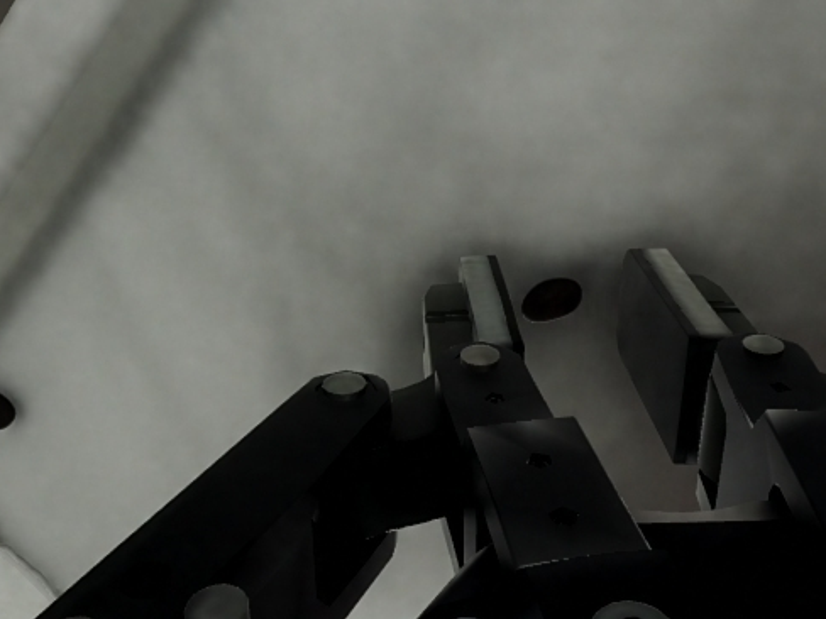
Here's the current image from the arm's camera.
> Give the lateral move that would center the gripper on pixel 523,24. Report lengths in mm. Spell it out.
left by eight millimetres
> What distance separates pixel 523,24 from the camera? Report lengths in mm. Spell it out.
one hundred fifty-eight millimetres
